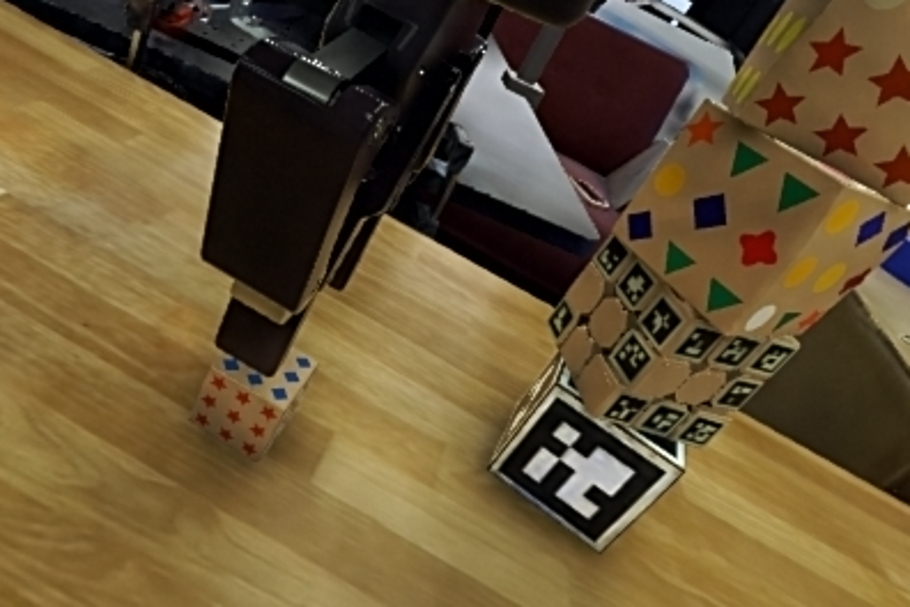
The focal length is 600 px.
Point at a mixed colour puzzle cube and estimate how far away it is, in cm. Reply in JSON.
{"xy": [757, 235], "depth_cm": 18.5}
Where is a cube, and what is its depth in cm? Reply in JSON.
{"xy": [656, 352], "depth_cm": 20.9}
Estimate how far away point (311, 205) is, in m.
0.118
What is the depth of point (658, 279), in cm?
21.6
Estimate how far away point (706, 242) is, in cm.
19.8
